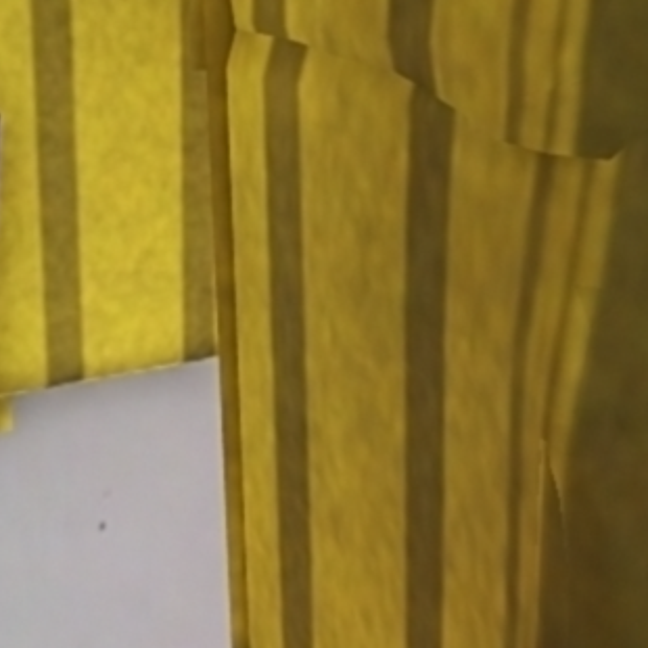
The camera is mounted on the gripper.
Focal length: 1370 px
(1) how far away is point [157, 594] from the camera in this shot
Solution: 272 millimeters
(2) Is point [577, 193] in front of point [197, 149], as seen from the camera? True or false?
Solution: True
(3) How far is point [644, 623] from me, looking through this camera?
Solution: 71 millimeters
